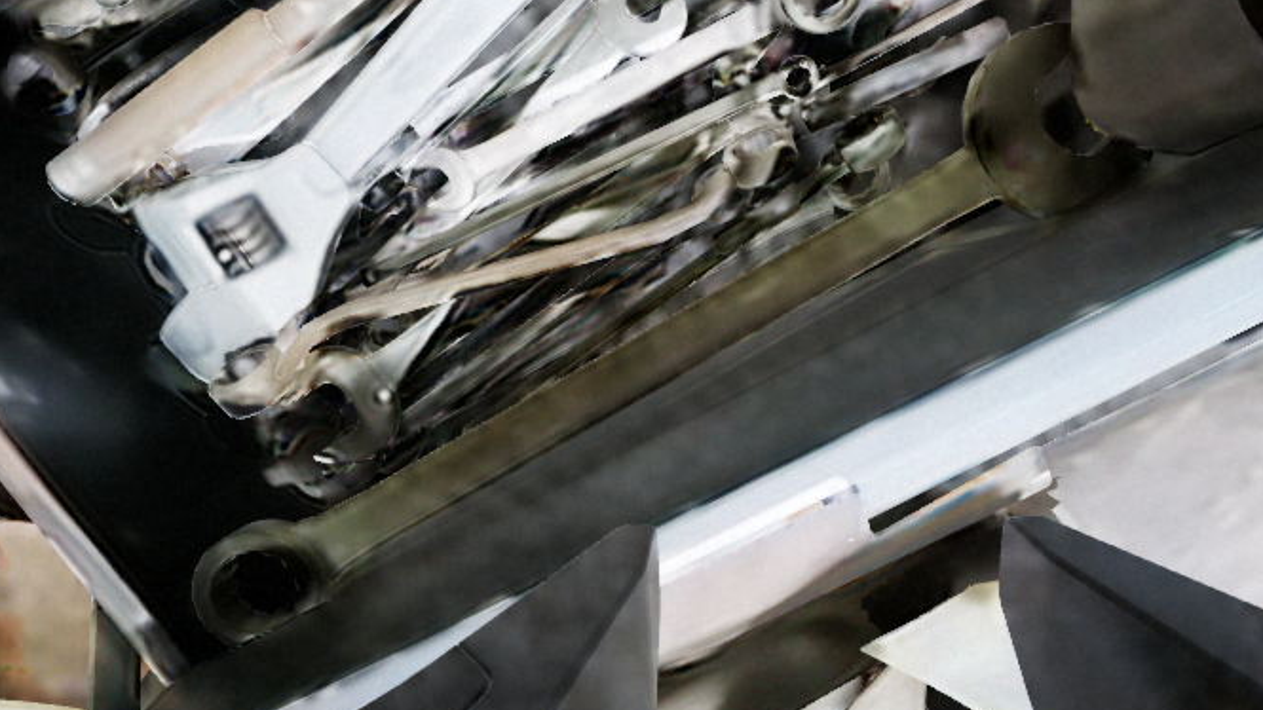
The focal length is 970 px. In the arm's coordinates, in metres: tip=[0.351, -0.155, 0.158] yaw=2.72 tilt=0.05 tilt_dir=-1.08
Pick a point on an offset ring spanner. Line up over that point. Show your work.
Offset ring spanner: pixel (753, 162)
Going straight down, the gripper lands at: (787, 292)
Error right in the image ≈ -0.009 m
Error up in the image ≈ 0.033 m
Image right, in the arm's axes = (cos(yaw), sin(yaw)) = (cos(2.72), sin(2.72)) = (-0.912, 0.409)
Image up, in the arm's axes = (-sin(yaw), cos(yaw)) = (-0.409, -0.912)
Move = error right · image right + error up · image up = -0.009 · (-0.912, 0.409) + 0.033 · (-0.409, -0.912) = (-0.005, -0.034) m
New position = tip + move = (0.351, -0.155) + (-0.005, -0.034) = (0.346, -0.189) m
Distance to move = √((-0.005)² + (-0.034)²) = 0.034 m
Lined up already (within 0.02 m)? 0.034 ≥ 0.02, so no
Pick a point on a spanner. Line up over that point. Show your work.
Spanner: pixel (547, 416)
Going straight down, the gripper lands at: (787, 292)
Error right in the image ≈ -0.065 m
Error up in the image ≈ -0.030 m
Image right, in the arm's axes = (cos(yaw), sin(yaw)) = (cos(2.72), sin(2.72)) = (-0.912, 0.409)
Image up, in the arm's axes = (-sin(yaw), cos(yaw)) = (-0.409, -0.912)
Move = error right · image right + error up · image up = -0.065 · (-0.912, 0.409) + (-0.030) · (-0.409, -0.912) = (0.072, 0.001) m
New position = tip + move = (0.351, -0.155) + (0.072, 0.001) = (0.423, -0.154) m
Distance to move = √(0.072² + 0.001²) = 0.072 m
Lined up already (within 0.02 m)? 0.072 ≥ 0.02, so no
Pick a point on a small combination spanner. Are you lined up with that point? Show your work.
Small combination spanner: pixel (466, 162)
Going straight down, the gripper lands at: (787, 292)
Error right in the image ≈ -0.091 m
Error up in the image ≈ 0.035 m
Image right, in the arm's axes = (cos(yaw), sin(yaw)) = (cos(2.72), sin(2.72)) = (-0.912, 0.409)
Image up, in the arm's axes = (-sin(yaw), cos(yaw)) = (-0.409, -0.912)
Move = error right · image right + error up · image up = -0.091 · (-0.912, 0.409) + 0.035 · (-0.409, -0.912) = (0.069, -0.069) m
New position = tip + move = (0.351, -0.155) + (0.069, -0.069) = (0.420, -0.224) m
Distance to move = √(0.069² + (-0.069)²) = 0.098 m
Lined up (within 0.02 m)? 0.098 ≥ 0.02, so no
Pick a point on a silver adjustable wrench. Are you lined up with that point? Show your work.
Silver adjustable wrench: pixel (215, 230)
Going straight down, the gripper lands at: (787, 292)
Error right in the image ≈ -0.162 m
Error up in the image ≈ 0.018 m
Image right, in the arm's axes = (cos(yaw), sin(yaw)) = (cos(2.72), sin(2.72)) = (-0.912, 0.409)
Image up, in the arm's axes = (-sin(yaw), cos(yaw)) = (-0.409, -0.912)
Move = error right · image right + error up · image up = -0.162 · (-0.912, 0.409) + 0.018 · (-0.409, -0.912) = (0.140, -0.083) m
New position = tip + move = (0.351, -0.155) + (0.140, -0.083) = (0.491, -0.238) m
Distance to move = √(0.140² + (-0.083)²) = 0.163 m
Lined up (within 0.02 m)? 0.163 ≥ 0.02, so no
